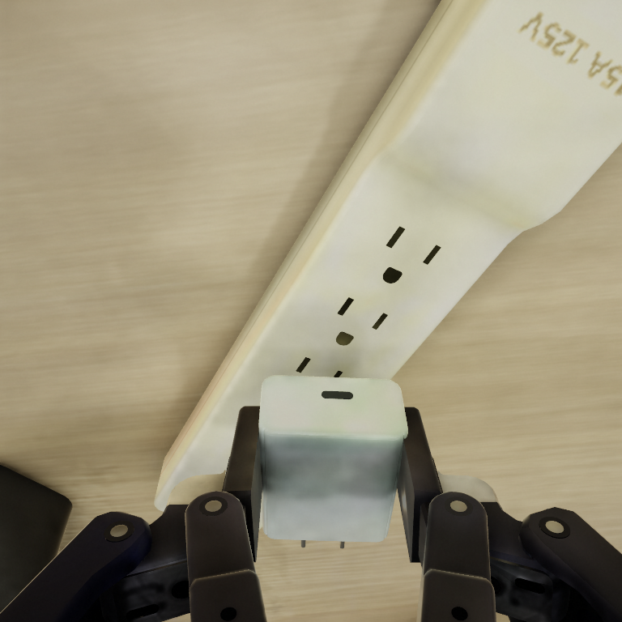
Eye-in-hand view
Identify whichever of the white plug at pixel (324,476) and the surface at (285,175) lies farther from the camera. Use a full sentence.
For the white plug at pixel (324,476) versus the surface at (285,175), the deeper object is the surface at (285,175).
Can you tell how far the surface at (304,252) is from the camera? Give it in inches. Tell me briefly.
The depth of the surface at (304,252) is 7.3 inches.
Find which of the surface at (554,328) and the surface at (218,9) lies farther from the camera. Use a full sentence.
Comparing the surface at (218,9) and the surface at (554,328), the more distant object is the surface at (554,328).
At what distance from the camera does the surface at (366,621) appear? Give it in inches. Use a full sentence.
By my estimate, the surface at (366,621) is 14.9 inches from the camera.
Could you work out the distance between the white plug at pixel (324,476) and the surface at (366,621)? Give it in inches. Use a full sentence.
Between the white plug at pixel (324,476) and the surface at (366,621), the distance is 10.7 inches.
